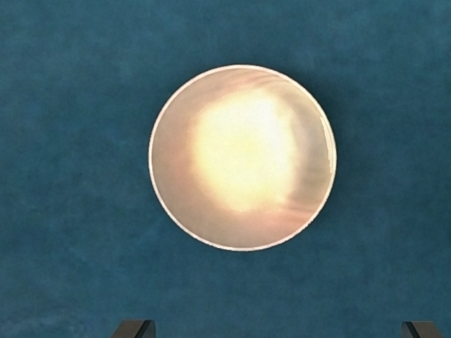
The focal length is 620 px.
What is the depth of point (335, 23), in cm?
43.5
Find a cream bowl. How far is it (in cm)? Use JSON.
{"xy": [220, 168], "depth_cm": 43.8}
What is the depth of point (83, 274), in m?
0.45
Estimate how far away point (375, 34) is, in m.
0.44
